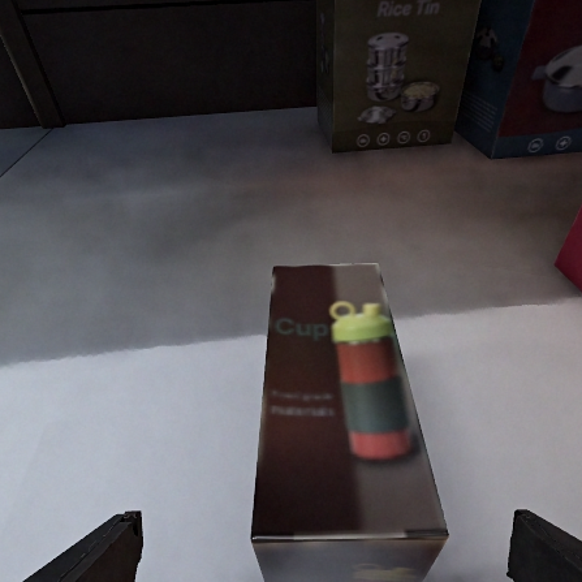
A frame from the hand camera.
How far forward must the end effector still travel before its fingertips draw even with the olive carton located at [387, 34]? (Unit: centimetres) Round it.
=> 37 cm
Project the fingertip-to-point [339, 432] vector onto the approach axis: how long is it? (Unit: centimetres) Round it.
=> 3 cm
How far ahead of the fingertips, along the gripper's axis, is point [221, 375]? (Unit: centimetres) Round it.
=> 14 cm
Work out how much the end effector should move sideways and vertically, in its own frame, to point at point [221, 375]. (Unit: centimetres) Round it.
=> left: 5 cm, down: 4 cm
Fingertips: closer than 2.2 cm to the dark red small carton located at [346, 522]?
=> yep
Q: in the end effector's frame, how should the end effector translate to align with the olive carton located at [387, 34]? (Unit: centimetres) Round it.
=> right: 8 cm, up: 22 cm
